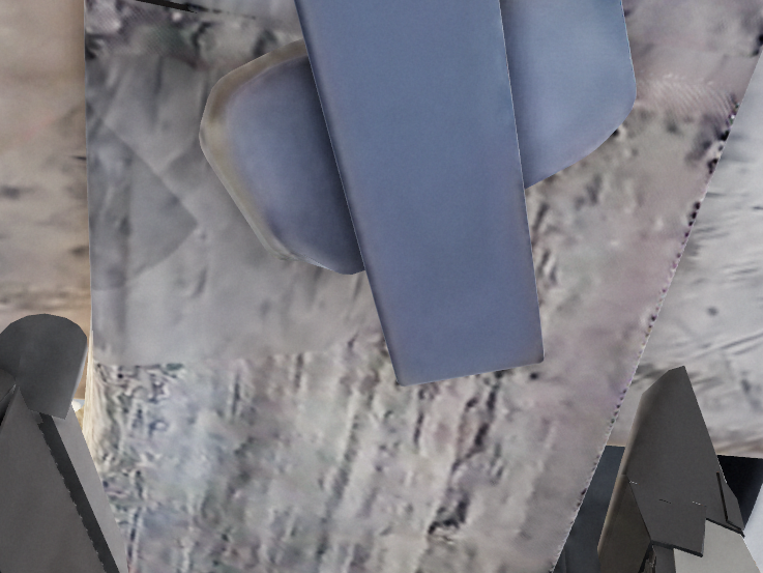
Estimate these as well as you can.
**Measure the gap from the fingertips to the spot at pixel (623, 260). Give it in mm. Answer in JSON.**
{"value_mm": 174}

